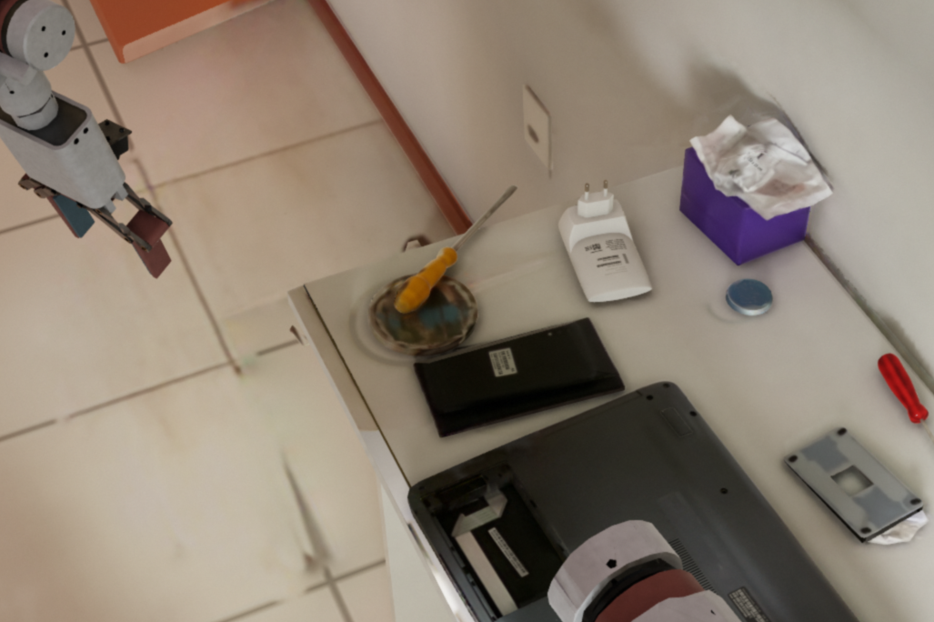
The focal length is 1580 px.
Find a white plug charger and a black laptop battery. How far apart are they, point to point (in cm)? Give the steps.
White plug charger: at (606, 242), depth ≈ 150.2 cm
Black laptop battery: at (555, 370), depth ≈ 139.5 cm
Difference across the image ≈ 13.0 cm
Depth difference = 150.2 - 139.5 = 10.7 cm
Total distance = √(difference across the image² + depth difference²) = √(13.0² + 10.7²) = 16.8 cm
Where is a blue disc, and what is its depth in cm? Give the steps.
Pixel: (746, 301)
Edges: (725, 296), (772, 296)
Apparent size = 772 - 725 = 47 px
Actual size ≈ 4.4 cm
Distance = focal length × actual size / apparent size = 1580 × 4.4 / 47 = 147.9 cm
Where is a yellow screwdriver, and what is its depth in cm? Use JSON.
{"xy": [412, 298], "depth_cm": 143.8}
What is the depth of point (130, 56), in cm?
293.0
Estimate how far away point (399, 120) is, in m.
2.743
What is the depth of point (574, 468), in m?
1.319
